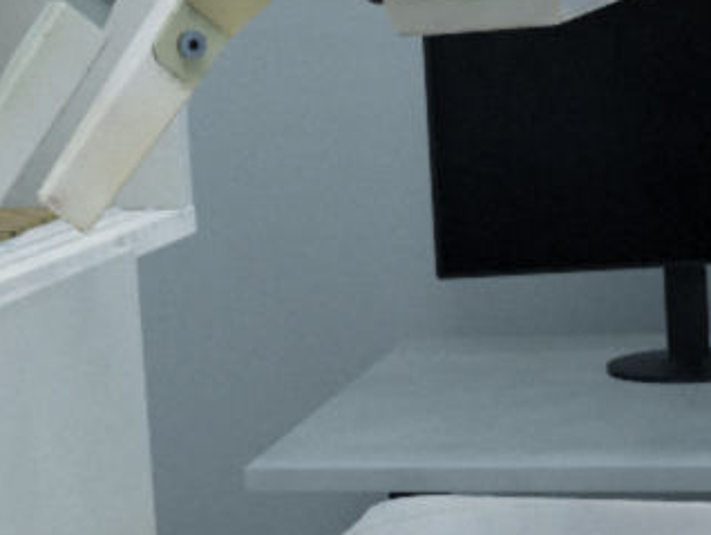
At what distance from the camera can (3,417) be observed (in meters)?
0.972

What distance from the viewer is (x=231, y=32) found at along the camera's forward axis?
80.9cm

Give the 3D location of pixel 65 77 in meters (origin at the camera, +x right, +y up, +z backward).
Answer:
(-0.087, 0.057, -0.875)

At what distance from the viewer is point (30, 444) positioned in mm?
996

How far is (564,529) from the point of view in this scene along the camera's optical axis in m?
1.194

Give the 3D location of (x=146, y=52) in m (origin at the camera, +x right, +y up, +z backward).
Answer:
(-0.058, 0.059, -0.801)

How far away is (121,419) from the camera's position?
1093 mm

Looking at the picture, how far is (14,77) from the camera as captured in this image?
34.17 inches

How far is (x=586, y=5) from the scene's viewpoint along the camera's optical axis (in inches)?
35.76

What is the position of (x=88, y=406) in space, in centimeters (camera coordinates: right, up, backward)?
(-9.7, -5.0, -105.6)

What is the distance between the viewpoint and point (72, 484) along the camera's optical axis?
1037 millimetres

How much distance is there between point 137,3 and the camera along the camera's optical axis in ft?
3.908
